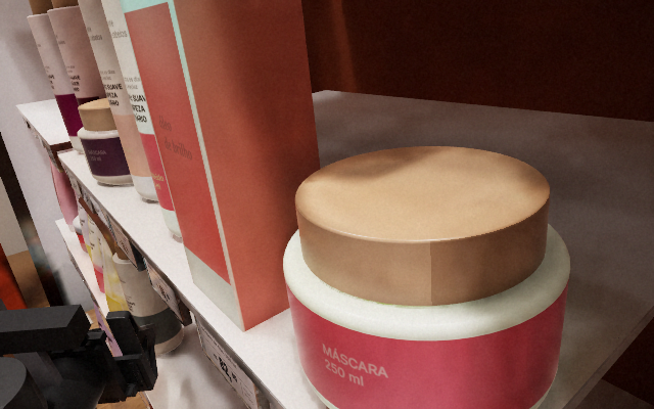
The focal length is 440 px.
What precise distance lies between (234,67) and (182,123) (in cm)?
2.8

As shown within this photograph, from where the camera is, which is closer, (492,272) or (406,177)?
(492,272)

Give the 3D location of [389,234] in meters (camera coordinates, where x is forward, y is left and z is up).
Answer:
(0.108, -0.015, -0.007)

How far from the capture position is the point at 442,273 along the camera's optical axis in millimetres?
107

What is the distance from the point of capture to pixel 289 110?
0.563 ft

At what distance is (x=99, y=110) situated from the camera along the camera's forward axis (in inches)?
14.30

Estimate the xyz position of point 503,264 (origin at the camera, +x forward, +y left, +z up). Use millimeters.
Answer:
(110, -44, -15)

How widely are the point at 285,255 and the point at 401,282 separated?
0.161ft

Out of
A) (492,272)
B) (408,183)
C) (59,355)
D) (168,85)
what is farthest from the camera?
(59,355)

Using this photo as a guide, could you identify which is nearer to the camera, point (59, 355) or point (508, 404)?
point (508, 404)

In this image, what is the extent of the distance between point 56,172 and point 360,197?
101.8 centimetres

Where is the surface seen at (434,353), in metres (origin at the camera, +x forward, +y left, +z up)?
(0.108, -0.026, -0.036)

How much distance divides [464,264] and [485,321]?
15 mm

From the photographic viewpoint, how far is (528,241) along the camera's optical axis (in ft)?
0.369

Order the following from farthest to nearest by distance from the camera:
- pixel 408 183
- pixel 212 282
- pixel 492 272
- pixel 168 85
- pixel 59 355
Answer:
pixel 59 355, pixel 212 282, pixel 168 85, pixel 408 183, pixel 492 272

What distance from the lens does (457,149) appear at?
0.532ft

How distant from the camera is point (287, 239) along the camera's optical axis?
187 mm

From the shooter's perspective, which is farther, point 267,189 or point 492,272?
point 267,189

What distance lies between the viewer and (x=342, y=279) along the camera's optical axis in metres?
0.119

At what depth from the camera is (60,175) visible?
95.4cm

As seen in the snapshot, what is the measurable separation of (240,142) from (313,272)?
60mm

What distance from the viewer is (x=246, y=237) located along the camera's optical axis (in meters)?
0.174

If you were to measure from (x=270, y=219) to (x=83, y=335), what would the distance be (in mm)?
280
